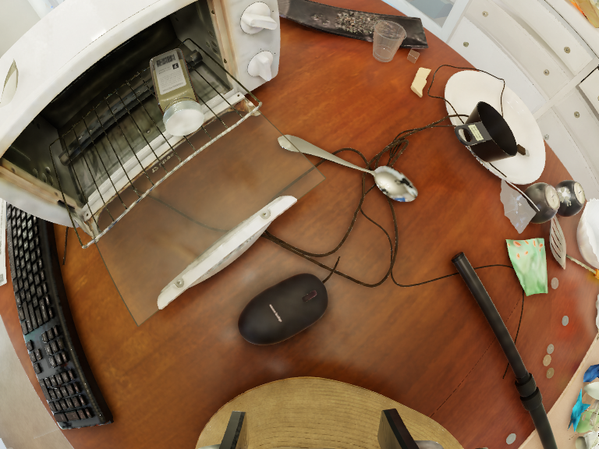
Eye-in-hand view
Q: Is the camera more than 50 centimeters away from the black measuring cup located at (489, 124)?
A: no
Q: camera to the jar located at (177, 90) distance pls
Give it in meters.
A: 0.248 meters
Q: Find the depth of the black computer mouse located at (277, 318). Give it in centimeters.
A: 27.3 centimeters
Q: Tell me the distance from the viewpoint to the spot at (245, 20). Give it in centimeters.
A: 23.1 centimeters
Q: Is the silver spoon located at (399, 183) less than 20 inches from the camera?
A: yes
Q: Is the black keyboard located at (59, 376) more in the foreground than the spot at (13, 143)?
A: no
